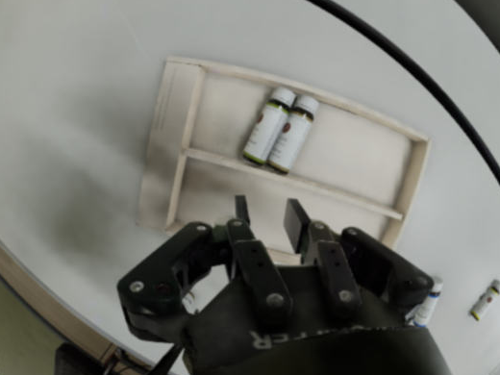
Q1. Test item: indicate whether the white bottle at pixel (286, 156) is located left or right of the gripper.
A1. right

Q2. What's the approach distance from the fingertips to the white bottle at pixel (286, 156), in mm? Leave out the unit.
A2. 66

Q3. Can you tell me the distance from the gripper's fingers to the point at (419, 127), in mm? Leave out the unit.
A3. 220

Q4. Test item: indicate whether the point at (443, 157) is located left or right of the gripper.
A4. right

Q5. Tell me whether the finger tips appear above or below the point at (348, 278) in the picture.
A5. above

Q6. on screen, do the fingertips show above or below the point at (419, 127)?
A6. below

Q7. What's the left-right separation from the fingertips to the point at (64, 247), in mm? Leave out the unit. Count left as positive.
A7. 272

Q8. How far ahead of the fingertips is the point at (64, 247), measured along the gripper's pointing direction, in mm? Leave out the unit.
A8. 112

